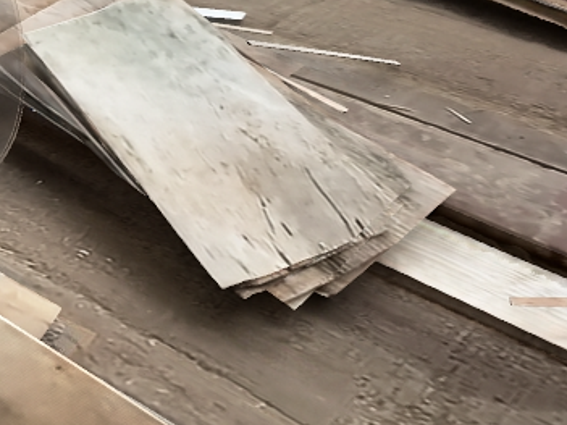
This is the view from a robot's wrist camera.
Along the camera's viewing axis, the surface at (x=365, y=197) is 66.2 centimetres out.
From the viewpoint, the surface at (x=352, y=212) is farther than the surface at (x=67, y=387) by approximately 16.6 centimetres.
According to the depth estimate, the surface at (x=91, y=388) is 48.6 centimetres from the camera.
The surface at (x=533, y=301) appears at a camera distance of 59.3 centimetres.
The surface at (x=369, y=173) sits 68.1 centimetres from the camera.
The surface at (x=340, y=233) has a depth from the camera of 63.9 centimetres.
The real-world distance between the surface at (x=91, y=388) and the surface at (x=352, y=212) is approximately 24.4 centimetres.
